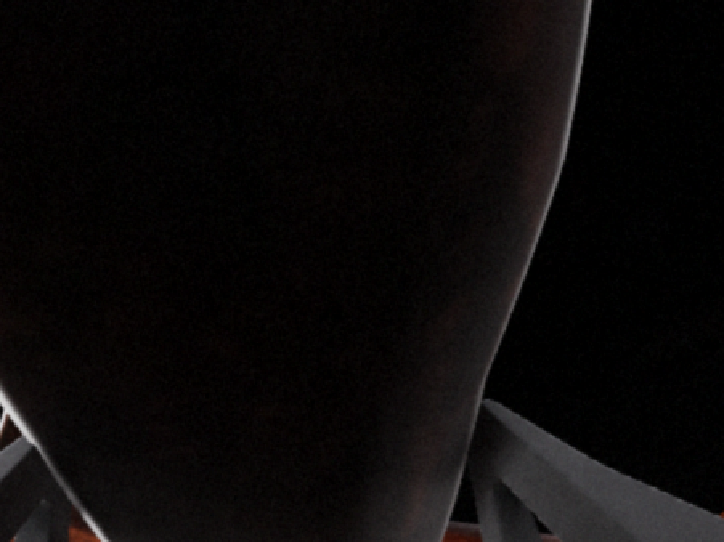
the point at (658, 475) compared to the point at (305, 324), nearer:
The point at (305, 324).
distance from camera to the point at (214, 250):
0.061 m.
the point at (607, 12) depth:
0.139 m.
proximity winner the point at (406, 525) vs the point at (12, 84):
The point at (12, 84).
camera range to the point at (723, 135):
0.150 m.
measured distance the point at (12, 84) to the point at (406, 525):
0.093 m.
